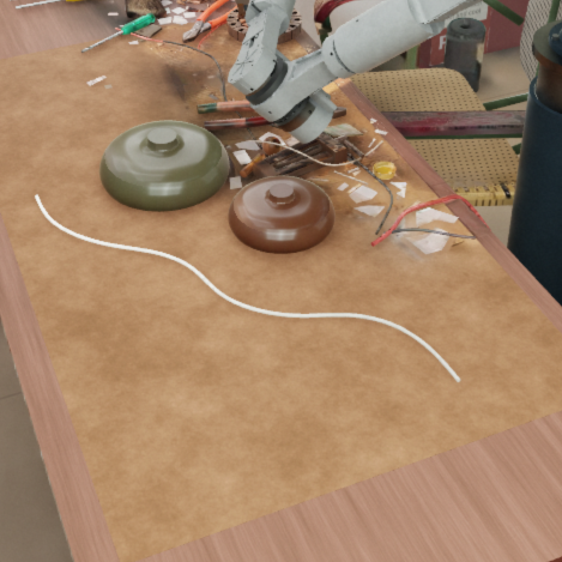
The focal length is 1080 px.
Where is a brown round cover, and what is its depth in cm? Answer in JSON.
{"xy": [291, 207], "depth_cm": 137.9}
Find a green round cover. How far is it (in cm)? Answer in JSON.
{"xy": [145, 175], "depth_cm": 143.1}
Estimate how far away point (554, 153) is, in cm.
156.5
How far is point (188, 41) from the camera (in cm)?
182.2
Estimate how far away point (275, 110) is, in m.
1.290
